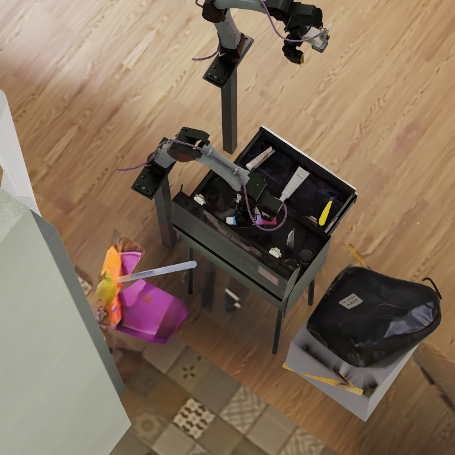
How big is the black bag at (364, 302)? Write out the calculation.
Actual size ≈ 37.1 cm
Endpoints: (333, 279), (418, 343)
Size in pixels = sqrt((418 - 333)^2 + (343 - 279)^2) = 106 px
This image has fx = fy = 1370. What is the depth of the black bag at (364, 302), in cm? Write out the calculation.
Distance = focal length * actual size / size in pixels = 1370 * 37.1 / 106 = 479.5 cm
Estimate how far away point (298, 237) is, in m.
4.47
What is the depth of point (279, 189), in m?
4.60
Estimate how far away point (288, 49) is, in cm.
427.8
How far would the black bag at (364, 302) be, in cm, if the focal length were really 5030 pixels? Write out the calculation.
Distance = focal length * actual size / size in pixels = 5030 * 37.1 / 106 = 1760.5 cm
